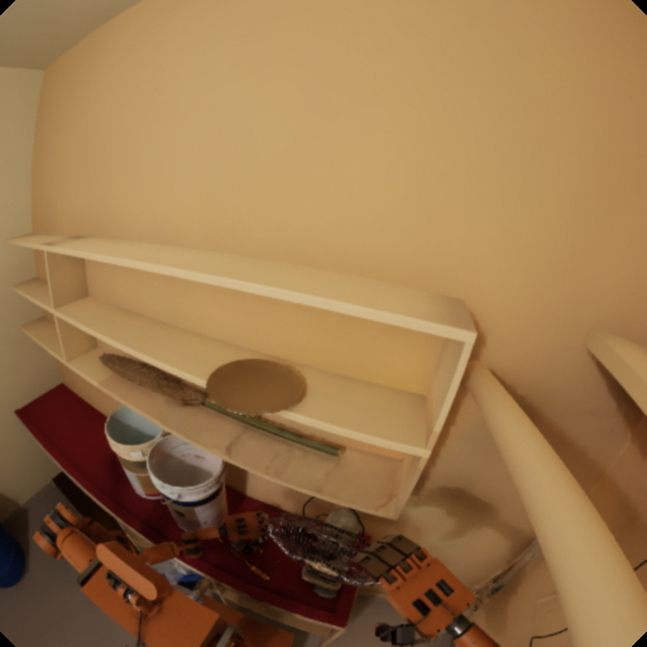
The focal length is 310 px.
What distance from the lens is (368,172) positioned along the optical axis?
0.683 meters

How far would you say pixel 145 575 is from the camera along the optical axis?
1.109ft

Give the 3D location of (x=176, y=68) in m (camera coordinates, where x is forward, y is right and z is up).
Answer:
(0.706, -0.499, 0.863)

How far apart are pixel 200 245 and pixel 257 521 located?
1.056 meters

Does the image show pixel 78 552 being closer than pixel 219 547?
Yes

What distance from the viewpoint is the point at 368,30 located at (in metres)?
0.533

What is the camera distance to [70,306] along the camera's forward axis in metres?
1.085

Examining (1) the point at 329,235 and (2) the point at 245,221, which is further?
(2) the point at 245,221

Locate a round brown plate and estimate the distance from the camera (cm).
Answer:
(281, 391), 78.8 cm

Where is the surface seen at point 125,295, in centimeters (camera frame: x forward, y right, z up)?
(110.8, -83.2, 12.0)

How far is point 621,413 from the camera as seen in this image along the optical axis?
63.6 cm

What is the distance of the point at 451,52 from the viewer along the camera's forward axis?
0.498 metres

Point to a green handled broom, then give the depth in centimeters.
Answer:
(133, 367), 112.8 centimeters

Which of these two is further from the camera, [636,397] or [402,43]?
[402,43]

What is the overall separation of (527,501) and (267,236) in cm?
82.0

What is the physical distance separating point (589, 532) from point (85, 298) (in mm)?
1762

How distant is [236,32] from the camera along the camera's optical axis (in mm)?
614

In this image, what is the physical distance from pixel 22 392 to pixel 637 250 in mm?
3154

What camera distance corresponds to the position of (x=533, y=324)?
671 mm
